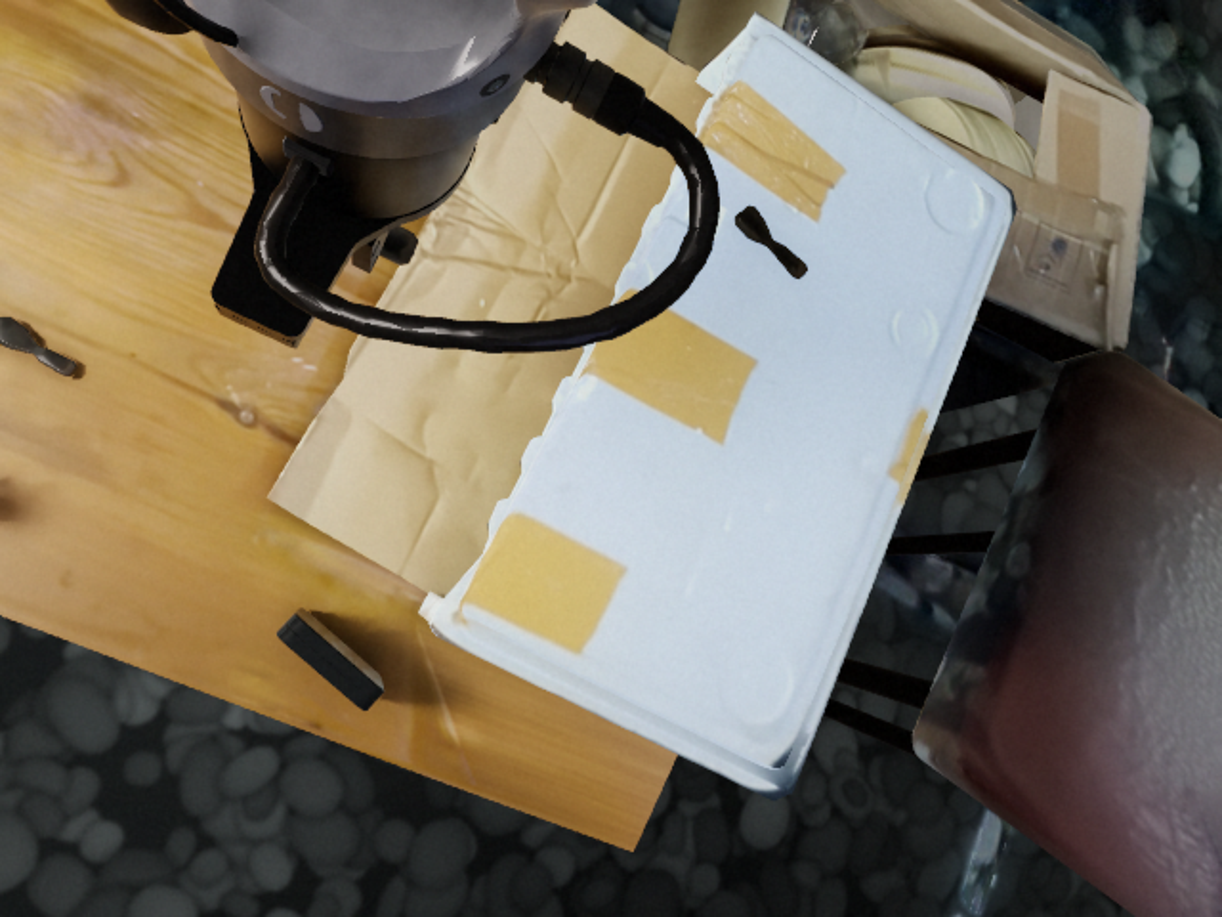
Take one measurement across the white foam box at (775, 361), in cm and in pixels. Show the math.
True span: about 37.7 cm
Opposite edges: (598, 716), (901, 110)
Span in the image = sqrt((901 - 598)^2 + (716 - 110)^2) = 678 px
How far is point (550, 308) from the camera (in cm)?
51.1
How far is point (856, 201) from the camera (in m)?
0.489
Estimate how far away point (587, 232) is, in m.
0.522
